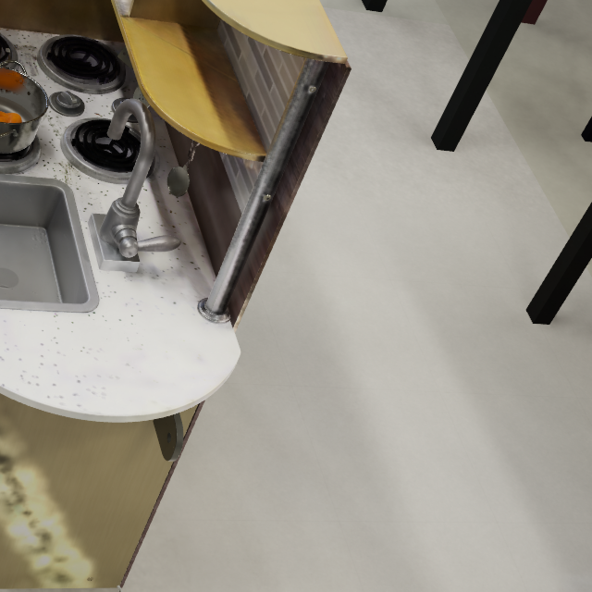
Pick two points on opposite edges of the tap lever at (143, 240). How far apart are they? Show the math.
Actual size: about 7.5 cm
Edges: (116, 245), (174, 235)
Apparent size = sqrt((174 - 116)^2 + (245 - 235)^2) = 59 px
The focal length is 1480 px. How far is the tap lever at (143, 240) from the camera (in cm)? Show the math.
Distance from the camera = focal length * actual size / apparent size = 1480 * 7.5 / 59 = 188.1 cm
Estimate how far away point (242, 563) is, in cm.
235.5
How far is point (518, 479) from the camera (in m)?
2.675
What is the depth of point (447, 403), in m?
2.771
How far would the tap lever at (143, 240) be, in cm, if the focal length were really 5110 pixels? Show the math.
Distance from the camera = focal length * actual size / apparent size = 5110 * 7.5 / 59 = 649.6 cm
